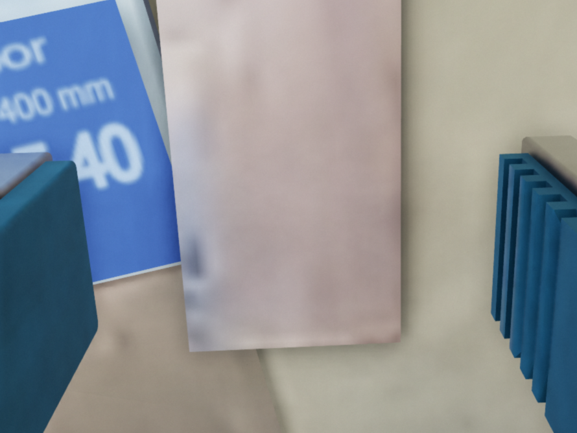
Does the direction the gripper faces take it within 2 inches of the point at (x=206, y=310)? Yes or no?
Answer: yes
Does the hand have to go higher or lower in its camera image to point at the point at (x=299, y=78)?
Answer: up
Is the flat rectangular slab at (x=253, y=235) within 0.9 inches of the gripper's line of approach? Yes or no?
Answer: yes
